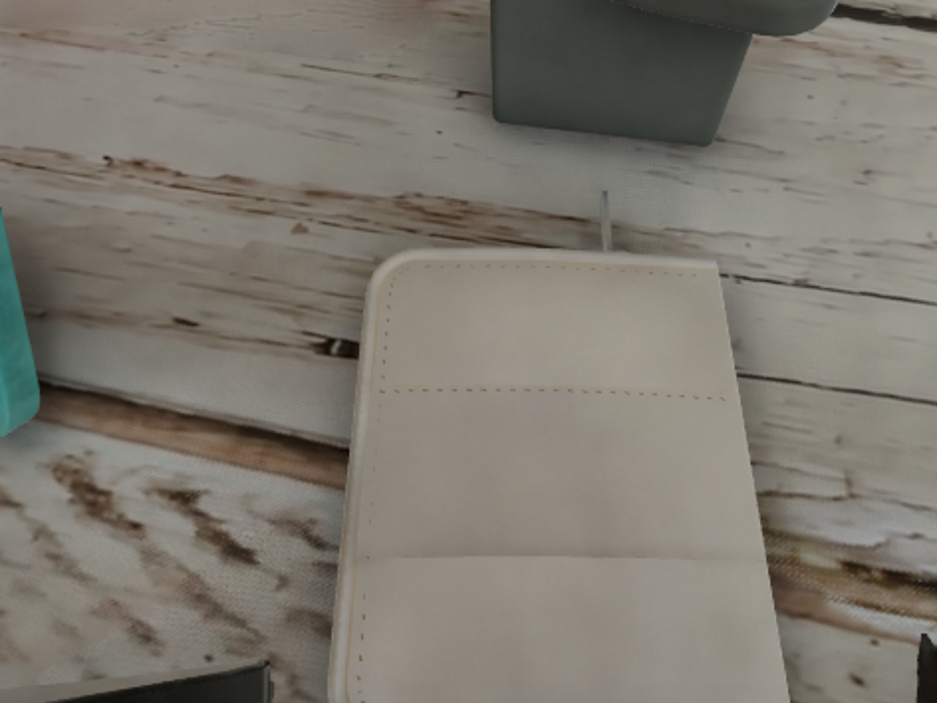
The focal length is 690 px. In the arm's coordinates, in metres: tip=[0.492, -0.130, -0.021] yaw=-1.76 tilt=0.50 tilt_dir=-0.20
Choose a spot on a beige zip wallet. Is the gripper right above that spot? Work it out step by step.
Beige zip wallet: pixel (572, 378)
Going straight down, the gripper lands at: (579, 698)
Gap right in the picture ~ 0.002 m
Gap up in the picture ~ 0.065 m
Picture right, in the arm's axes = (cos(yaw), sin(yaw)) = (cos(-1.76), sin(-1.76)) = (-0.188, -0.982)
Picture up, in the arm's axes = (-sin(yaw), cos(yaw)) = (0.982, -0.188)
Move = gap right * picture right + gap up * picture up = 0.002 * (-0.188, -0.982) + 0.065 * (0.982, -0.188) = (0.063, -0.014) m
Target = tip + move = (0.492, -0.130) + (0.063, -0.014) = (0.555, -0.144) m
Length of the move = sqrt(0.063**2 + (-0.014)**2) = 0.065 m
Lined up (within 0.02 m)? 0.065 >= 0.02, so no
